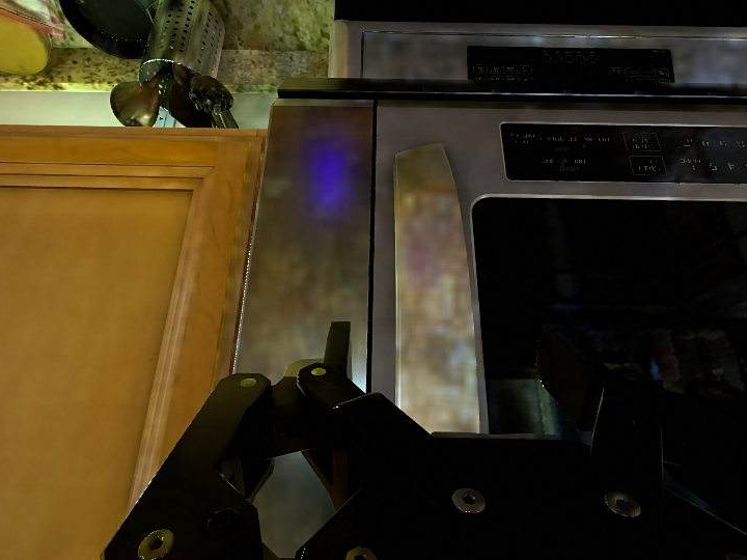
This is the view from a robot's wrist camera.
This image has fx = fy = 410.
In image space, the end effector points at the point at (140,162) after moving up.
From the viewpoint of this photo, the point at (140,162) is 367 mm away.
Relative to where the gripper currently aims, the point at (479,130) lies 46 mm right and 85 mm up.
To face the point at (294,137) head-on, the hand should translate 82 mm left and 80 mm up.
Taken left-right from the claw, the point at (140,162) is located 234 mm left.
For the fingertips to be even with the point at (479,130), the arm must advance 153 mm.
The gripper's remaining advance to be level with the point at (294,137) is 148 mm.
